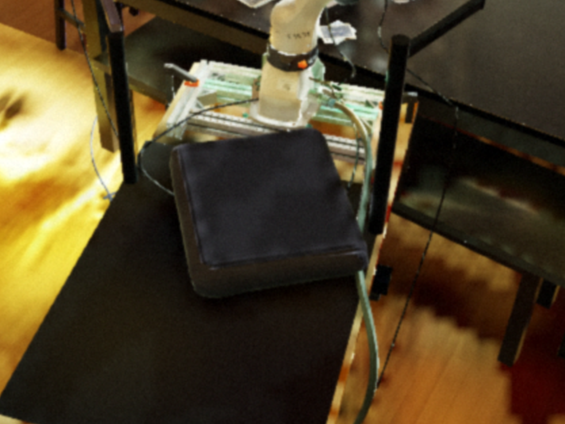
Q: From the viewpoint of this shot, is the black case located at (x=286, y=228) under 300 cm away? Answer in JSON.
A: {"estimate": true}
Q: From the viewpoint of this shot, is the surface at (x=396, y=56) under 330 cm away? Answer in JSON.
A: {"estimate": true}
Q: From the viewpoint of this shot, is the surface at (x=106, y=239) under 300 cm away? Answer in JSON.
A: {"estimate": true}
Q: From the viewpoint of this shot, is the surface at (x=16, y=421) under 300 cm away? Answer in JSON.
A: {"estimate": true}
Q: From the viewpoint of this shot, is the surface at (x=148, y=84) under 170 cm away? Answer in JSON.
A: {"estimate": false}
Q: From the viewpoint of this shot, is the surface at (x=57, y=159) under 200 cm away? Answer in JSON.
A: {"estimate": false}
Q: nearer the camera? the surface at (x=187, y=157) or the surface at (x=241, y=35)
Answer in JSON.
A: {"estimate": "surface at (x=187, y=157)"}
